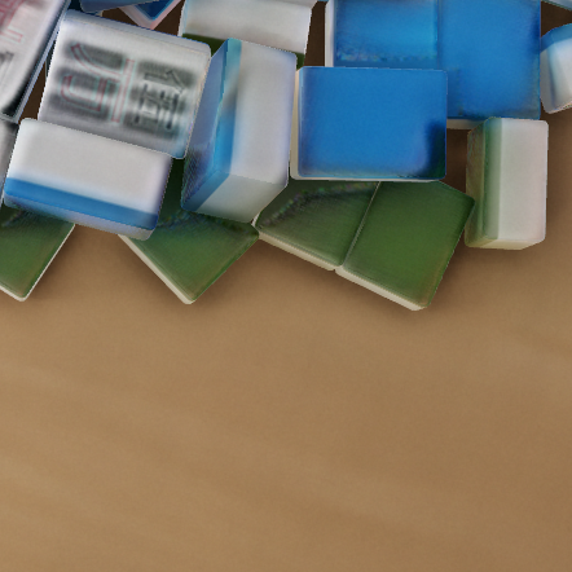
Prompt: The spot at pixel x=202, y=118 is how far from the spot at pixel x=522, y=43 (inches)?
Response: Approximately 4.0 inches.

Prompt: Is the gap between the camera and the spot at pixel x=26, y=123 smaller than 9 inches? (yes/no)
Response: No.

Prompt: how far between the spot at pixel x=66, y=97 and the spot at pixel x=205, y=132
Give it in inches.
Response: Approximately 1.6 inches.

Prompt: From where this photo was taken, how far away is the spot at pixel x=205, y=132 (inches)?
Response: Approximately 23.1 inches.

